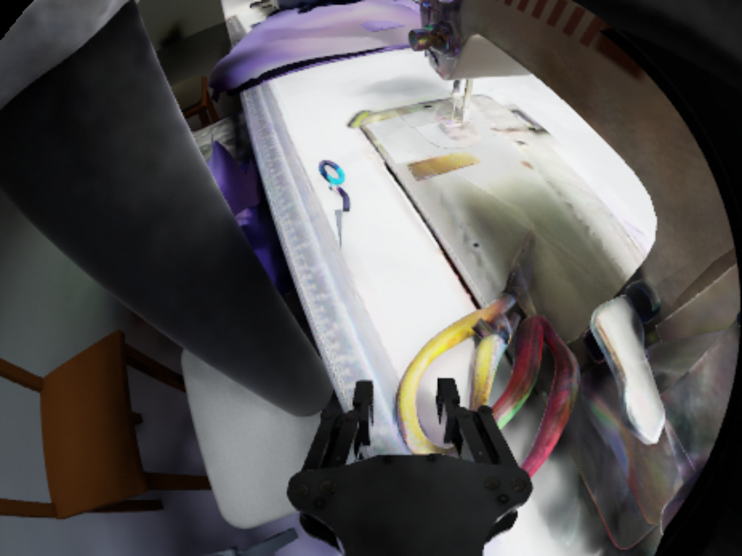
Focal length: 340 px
1. Along the gripper's pointing direction, how far is the fingertip plane from the sewing machine plate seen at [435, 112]?
a: 27.1cm
b: 54.9cm
a
2. Relative to the hand, does pixel [460, 4] fall on the left or right?
a: right
b: left
a
3. Compare pixel [582, 128] and pixel [305, 172]: which is nearer the fingertips?
a: pixel [305, 172]
b: pixel [582, 128]
a
4. For alignment with the sewing machine plate, how much vertical motion in the tool frame does the gripper need?
a: 15.8cm up
b: 15.8cm down
a
5. Along the gripper's pointing direction, how far is the fingertip plane from pixel [460, 4]?
a: 5.8cm
b: 10.7cm
b
